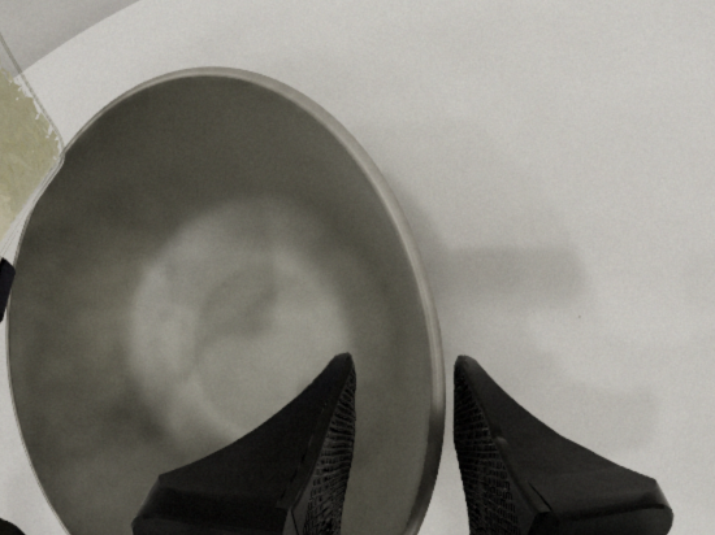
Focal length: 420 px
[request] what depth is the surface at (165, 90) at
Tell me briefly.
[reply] The distance from the camera to the surface at (165, 90) is 14.0 cm.
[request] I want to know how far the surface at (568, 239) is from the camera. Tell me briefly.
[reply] The depth of the surface at (568, 239) is 16.7 cm.
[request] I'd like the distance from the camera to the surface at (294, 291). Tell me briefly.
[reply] The surface at (294, 291) sits 20.7 cm from the camera.
